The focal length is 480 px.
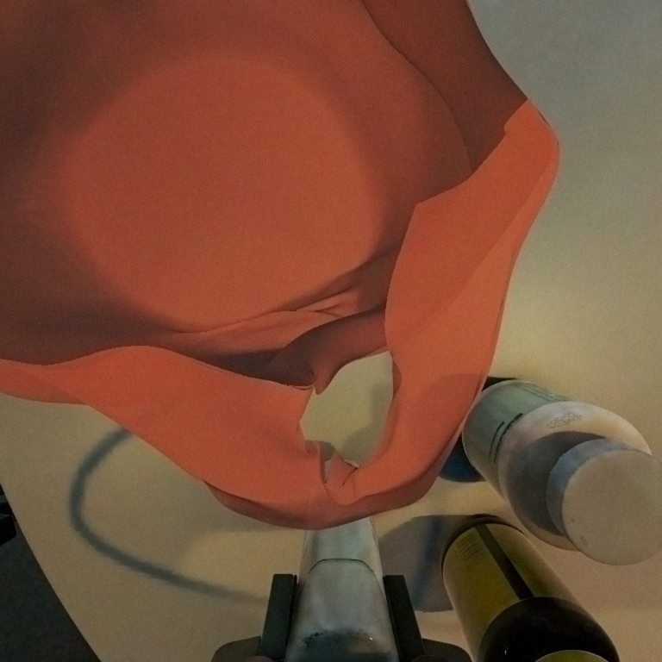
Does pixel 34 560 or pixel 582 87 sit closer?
pixel 582 87

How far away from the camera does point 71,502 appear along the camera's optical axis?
25.4cm

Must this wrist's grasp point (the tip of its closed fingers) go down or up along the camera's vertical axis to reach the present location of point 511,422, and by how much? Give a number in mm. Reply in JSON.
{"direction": "up", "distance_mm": 49}

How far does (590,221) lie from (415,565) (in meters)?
0.201

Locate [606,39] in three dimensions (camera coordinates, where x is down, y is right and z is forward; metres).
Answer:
(-0.146, 0.137, 0.238)

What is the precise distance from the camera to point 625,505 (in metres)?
0.152

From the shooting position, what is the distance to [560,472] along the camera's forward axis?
6.23 inches

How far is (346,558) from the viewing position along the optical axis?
0.436 ft

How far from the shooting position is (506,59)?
0.784 ft

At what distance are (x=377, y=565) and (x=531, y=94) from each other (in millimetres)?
229

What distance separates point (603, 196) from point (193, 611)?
0.305m

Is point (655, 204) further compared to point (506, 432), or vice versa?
point (655, 204)

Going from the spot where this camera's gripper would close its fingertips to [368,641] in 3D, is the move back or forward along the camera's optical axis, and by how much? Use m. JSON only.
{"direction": "back", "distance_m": 0.045}

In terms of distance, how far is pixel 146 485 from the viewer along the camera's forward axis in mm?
253

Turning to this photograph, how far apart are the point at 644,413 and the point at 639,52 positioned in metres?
0.182

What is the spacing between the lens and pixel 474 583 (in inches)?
8.02

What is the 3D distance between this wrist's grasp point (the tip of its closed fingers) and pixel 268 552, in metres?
0.114

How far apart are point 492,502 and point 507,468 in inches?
3.27

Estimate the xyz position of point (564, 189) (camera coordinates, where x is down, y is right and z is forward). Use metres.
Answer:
(-0.072, 0.118, 0.242)

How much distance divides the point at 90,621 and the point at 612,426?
0.902 ft

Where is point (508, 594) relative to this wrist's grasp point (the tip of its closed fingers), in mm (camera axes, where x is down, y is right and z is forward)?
(16, 66, 35)

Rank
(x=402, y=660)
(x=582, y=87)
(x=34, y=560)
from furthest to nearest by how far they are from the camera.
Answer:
(x=34, y=560), (x=582, y=87), (x=402, y=660)

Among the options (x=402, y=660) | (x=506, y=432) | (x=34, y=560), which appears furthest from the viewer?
(x=34, y=560)

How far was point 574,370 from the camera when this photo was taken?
0.808 feet

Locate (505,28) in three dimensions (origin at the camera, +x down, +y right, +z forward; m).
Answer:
(-0.152, 0.087, 0.238)

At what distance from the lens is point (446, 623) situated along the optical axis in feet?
0.833

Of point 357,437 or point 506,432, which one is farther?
point 357,437
